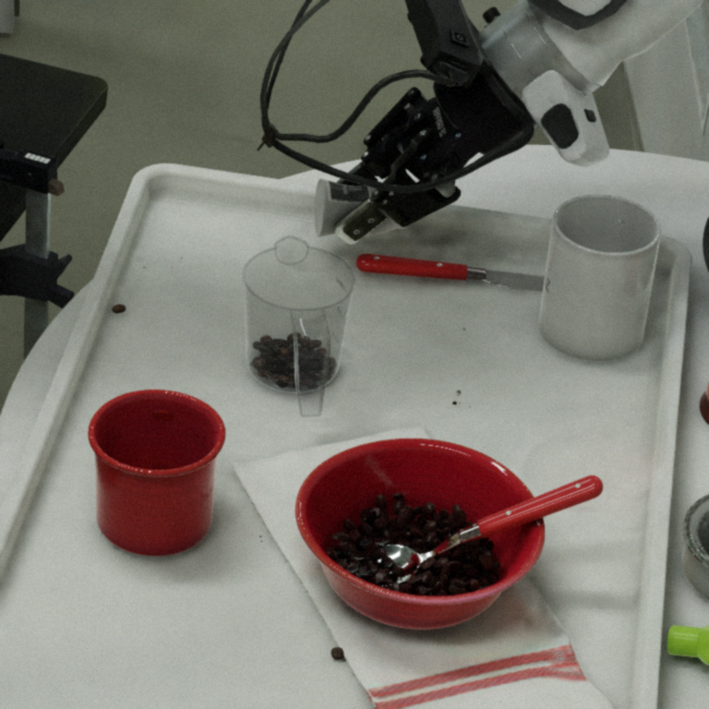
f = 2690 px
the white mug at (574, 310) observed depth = 2.0 m
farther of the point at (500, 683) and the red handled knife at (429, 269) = The red handled knife at (429, 269)
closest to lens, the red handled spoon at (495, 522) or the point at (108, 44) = The red handled spoon at (495, 522)
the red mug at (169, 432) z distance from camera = 1.8 m
